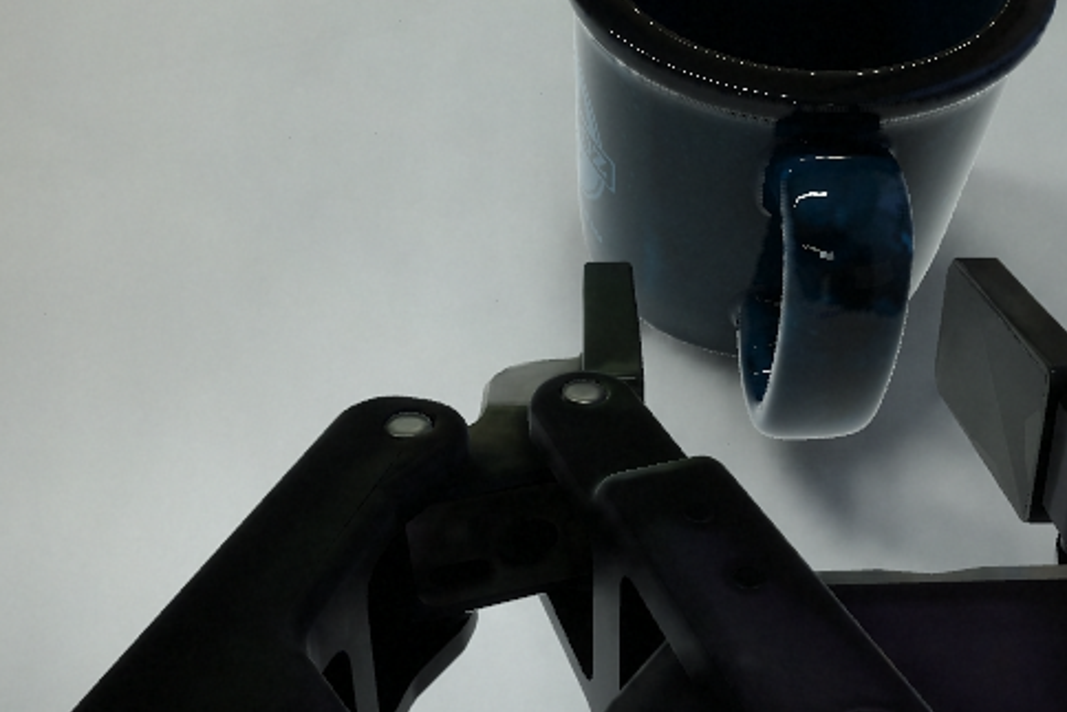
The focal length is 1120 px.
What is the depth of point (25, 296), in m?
0.29
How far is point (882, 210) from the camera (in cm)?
20.5
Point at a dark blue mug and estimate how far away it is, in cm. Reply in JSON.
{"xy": [768, 3], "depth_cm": 30.3}
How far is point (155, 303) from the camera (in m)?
0.29
